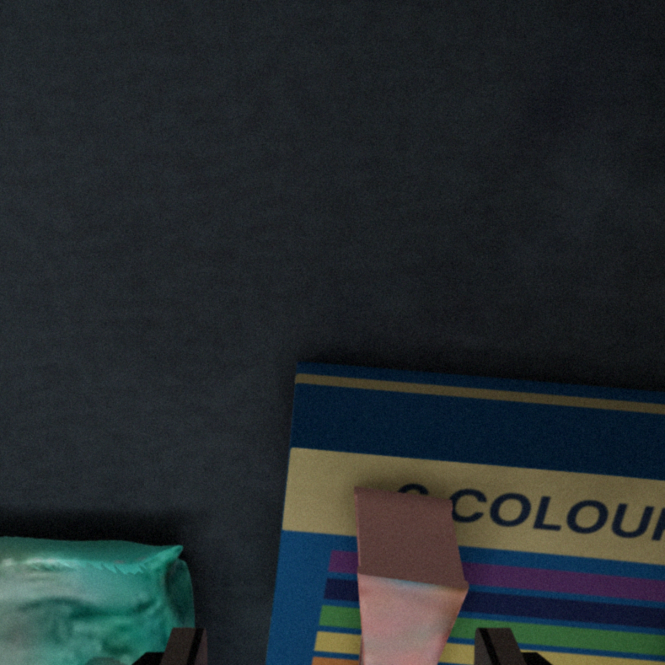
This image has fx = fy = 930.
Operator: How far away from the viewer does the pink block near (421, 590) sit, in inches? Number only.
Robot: 8.6
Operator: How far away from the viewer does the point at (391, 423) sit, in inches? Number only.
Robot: 10.1
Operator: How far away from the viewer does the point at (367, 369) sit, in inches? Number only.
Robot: 11.2
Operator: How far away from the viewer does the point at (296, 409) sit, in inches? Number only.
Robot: 10.2
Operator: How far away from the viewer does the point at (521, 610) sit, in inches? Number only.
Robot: 10.4
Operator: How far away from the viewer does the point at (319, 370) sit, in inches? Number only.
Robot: 11.1
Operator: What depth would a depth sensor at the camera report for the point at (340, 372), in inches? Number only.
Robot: 11.1
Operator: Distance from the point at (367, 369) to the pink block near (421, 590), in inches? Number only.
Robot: 3.3
